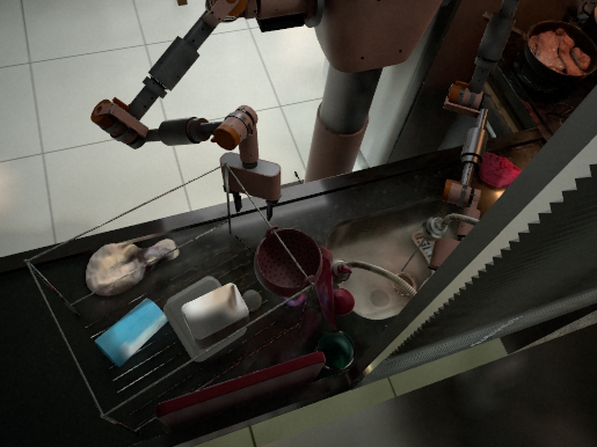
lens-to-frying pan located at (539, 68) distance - 1.62 m
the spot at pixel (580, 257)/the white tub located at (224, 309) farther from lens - The white tub located at (224, 309)
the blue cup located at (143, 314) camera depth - 1.18 m
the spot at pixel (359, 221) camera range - 1.48 m
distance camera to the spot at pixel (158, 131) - 1.20 m
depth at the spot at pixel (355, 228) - 1.50 m
